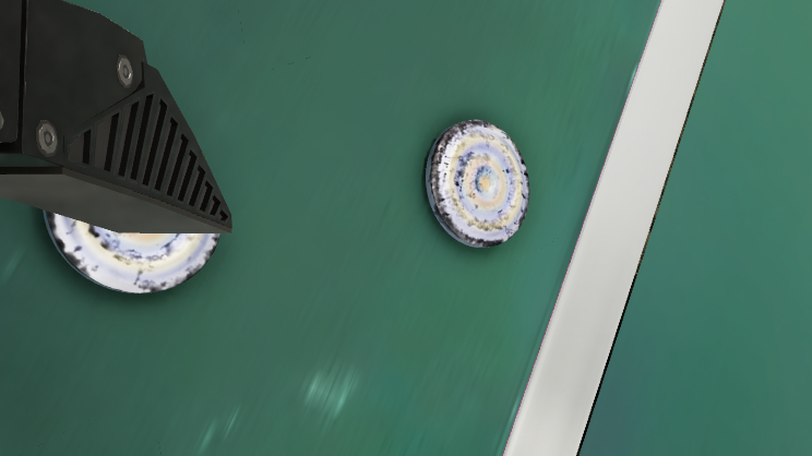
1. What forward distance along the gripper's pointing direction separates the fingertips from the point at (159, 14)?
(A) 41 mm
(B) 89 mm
(A)
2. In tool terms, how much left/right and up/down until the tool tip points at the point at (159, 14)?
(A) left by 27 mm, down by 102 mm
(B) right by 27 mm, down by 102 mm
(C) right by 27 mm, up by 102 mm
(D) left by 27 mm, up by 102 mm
(D)
